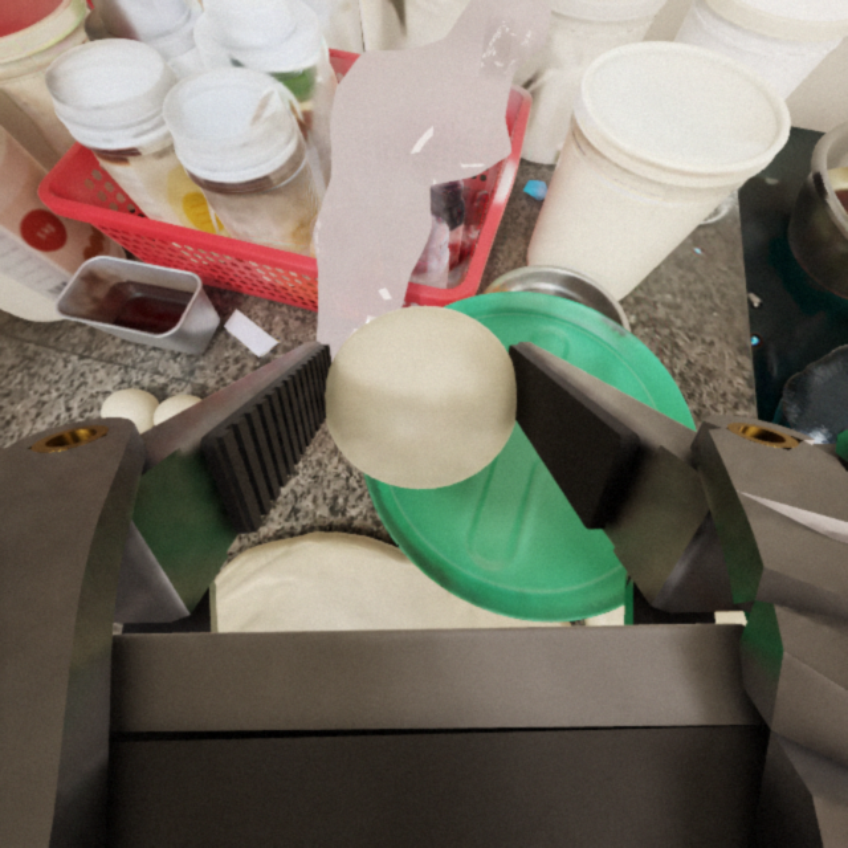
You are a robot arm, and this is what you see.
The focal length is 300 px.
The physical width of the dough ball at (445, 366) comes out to 5.8 cm.
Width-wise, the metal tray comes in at 9.4 cm.
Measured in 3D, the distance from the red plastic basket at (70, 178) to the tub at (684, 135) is 60.5 cm.
